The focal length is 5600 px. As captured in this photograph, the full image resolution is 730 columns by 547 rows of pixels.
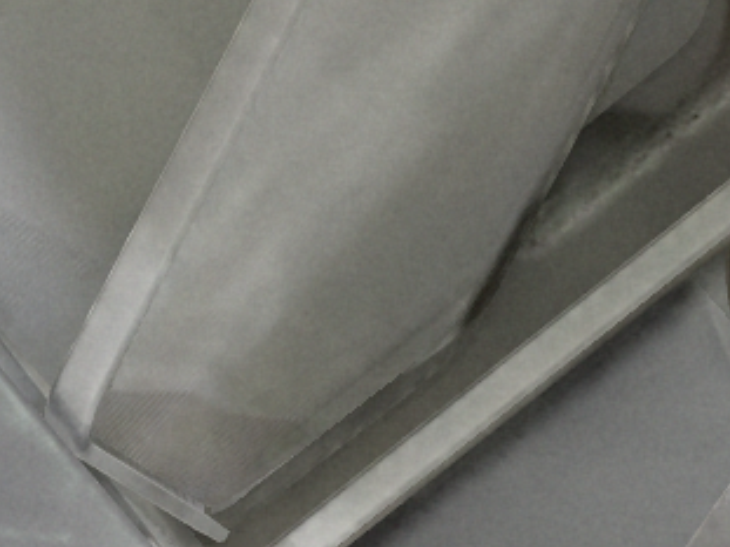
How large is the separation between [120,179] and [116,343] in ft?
0.37

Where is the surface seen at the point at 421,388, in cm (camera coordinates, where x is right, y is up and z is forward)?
(1.6, -3.2, 158.3)

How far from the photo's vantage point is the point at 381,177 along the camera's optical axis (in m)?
1.51

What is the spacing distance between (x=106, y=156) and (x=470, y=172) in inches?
4.16

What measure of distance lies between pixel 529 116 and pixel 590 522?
0.414 feet

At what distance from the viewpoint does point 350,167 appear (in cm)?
149.3

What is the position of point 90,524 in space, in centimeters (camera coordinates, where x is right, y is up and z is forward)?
(-6.7, -6.2, 137.5)

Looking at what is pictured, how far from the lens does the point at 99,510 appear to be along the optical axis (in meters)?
1.38

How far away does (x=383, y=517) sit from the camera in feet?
5.16

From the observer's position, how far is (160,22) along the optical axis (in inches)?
58.25

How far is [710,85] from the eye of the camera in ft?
5.33

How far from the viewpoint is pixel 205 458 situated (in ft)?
4.98

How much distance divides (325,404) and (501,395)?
9.1 centimetres

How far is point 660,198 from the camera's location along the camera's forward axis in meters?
1.61
